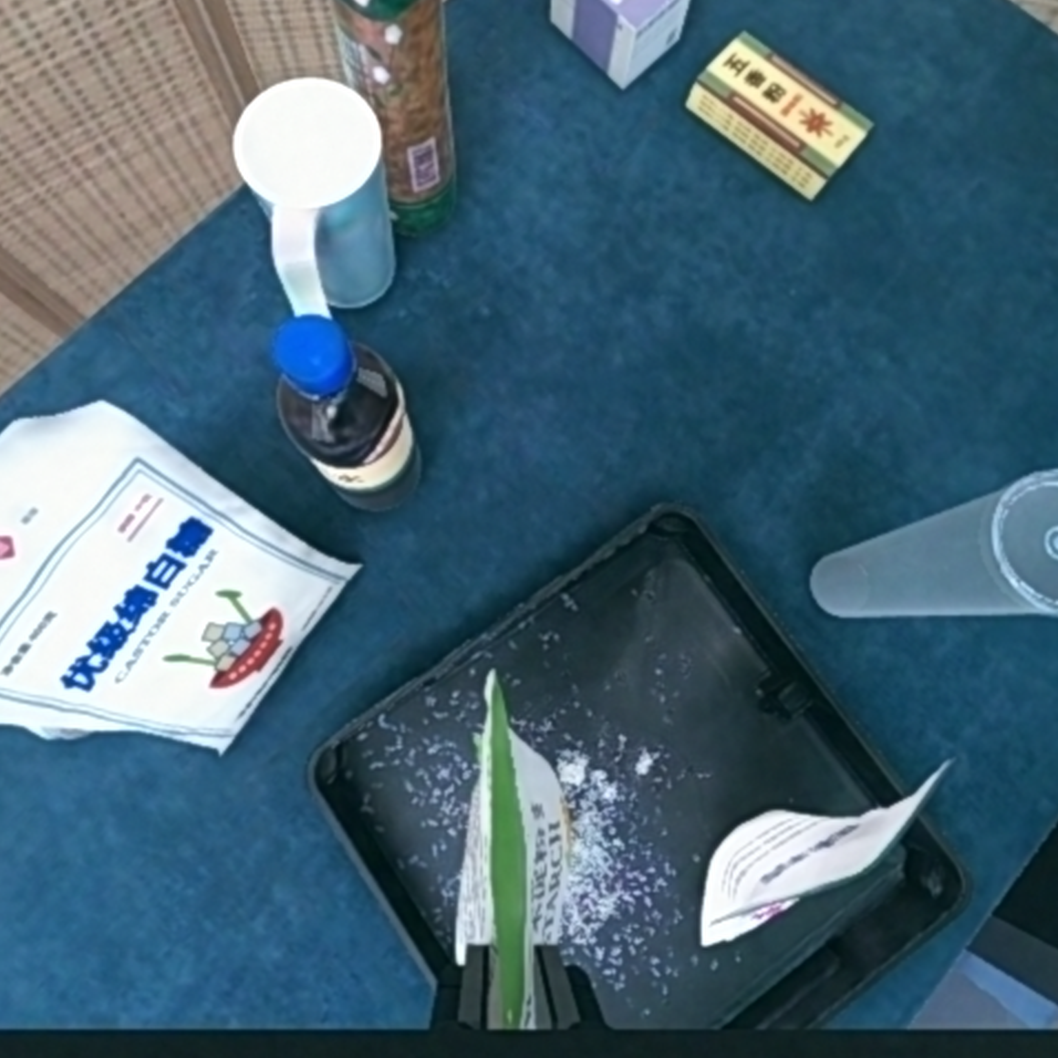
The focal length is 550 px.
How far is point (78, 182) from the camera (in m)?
0.861
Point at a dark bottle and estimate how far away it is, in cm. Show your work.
Position in the image: (379, 459)
Edge pixels: (307, 455), (404, 407)
Apparent size = √((404 - 307)² + (455 - 407)²) = 108 px
Actual size ≈ 5.3 cm
Distance from the camera = focal length · actual size / apparent size = 550 · 5.3 / 108 = 27.0 cm
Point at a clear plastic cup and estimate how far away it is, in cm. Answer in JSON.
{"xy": [928, 583], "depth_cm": 26.1}
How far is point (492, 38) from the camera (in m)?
0.423
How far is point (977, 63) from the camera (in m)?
0.423
